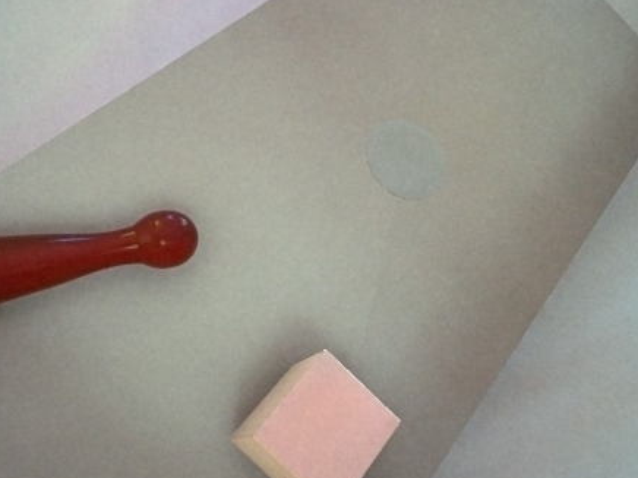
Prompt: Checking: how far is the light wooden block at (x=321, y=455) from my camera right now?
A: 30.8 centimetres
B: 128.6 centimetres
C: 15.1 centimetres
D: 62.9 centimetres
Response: C

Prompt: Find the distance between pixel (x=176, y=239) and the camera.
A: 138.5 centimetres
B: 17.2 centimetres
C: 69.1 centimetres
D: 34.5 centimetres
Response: B

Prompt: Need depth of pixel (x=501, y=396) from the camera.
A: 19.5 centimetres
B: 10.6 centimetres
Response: A

